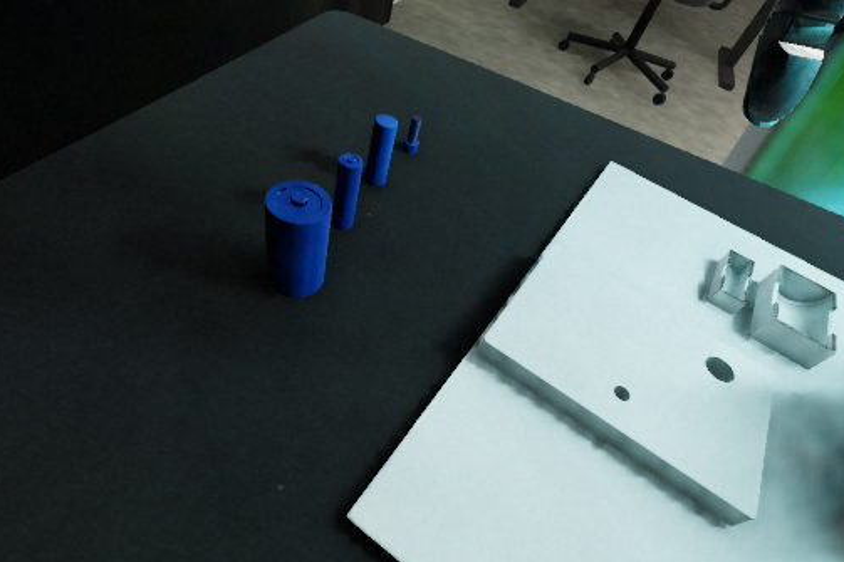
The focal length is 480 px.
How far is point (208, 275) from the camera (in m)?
0.274
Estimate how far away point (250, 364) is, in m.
0.244
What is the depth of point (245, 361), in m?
0.245
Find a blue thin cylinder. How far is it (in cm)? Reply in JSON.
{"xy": [346, 182], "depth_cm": 28.7}
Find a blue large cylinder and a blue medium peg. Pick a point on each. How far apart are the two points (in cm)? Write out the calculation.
Blue large cylinder: pixel (291, 202), depth: about 23.9 cm
Blue medium peg: pixel (388, 124), depth: about 31.7 cm
Gap in the image plane: about 8.3 cm
Depth gap = 31.7 - 23.9 = 7.8 cm
Distance = sqrt(gap in the image plane^2 + depth gap^2) = sqrt(8.3^2 + 7.8^2) = 11.4 cm
